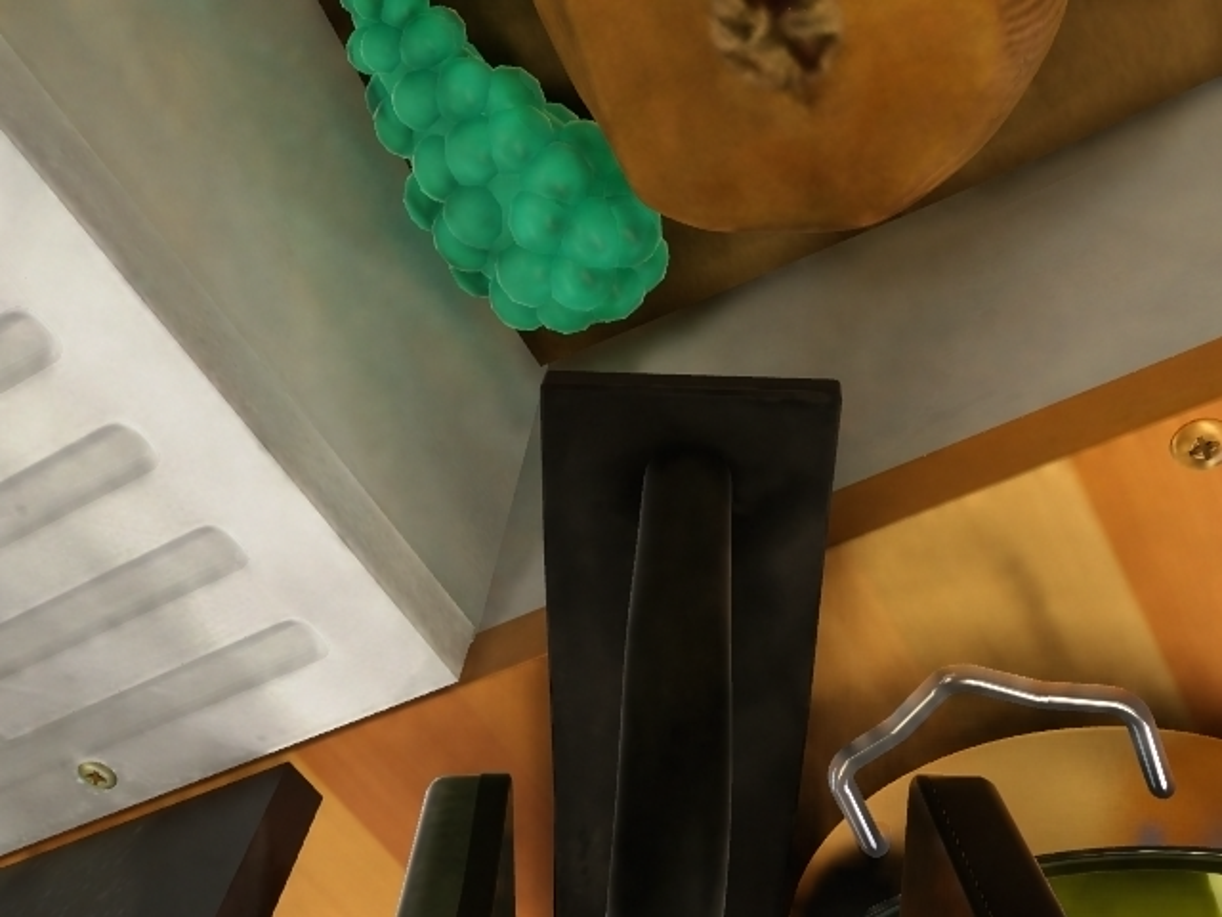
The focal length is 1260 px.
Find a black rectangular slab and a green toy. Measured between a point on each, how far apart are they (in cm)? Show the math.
Black rectangular slab: at (640, 579), depth ~ 12.9 cm
Green toy: at (495, 197), depth ~ 21.4 cm
Offset across the image ~ 6.1 cm
Depth offset = 21.4 - 12.9 = 8.5 cm
Straight-line distance = sqrt(offset across the image**2 + depth offset**2) = sqrt(6.1**2 + 8.5**2) = 10.5 cm
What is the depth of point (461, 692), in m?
0.181
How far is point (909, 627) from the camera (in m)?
0.165
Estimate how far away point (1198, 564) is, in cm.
15.5
